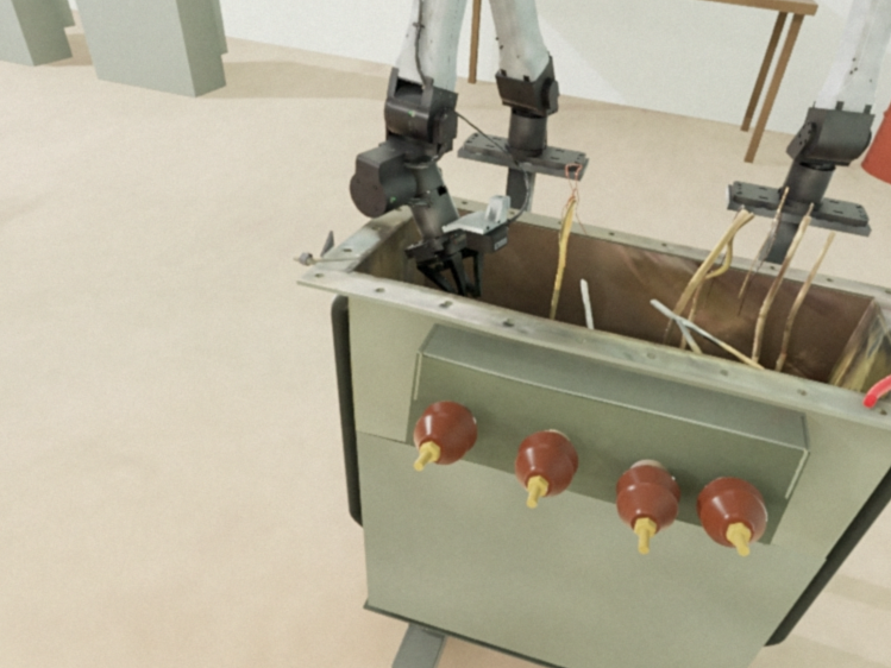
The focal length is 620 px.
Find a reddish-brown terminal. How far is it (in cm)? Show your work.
Position in the image: (744, 511)
Opposite edges: (713, 540), (751, 483)
Size in pixels = √((751 - 713)² + (540 - 483)²) = 69 px
Real size ≈ 7.1 cm
Depth = focal length · real size / size in pixels = 620 · 7.1 / 69 = 63.8 cm
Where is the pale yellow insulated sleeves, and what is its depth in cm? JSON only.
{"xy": [740, 219], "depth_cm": 80.2}
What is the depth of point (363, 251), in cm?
78.6
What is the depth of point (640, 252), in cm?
90.1
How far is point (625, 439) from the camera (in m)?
0.684
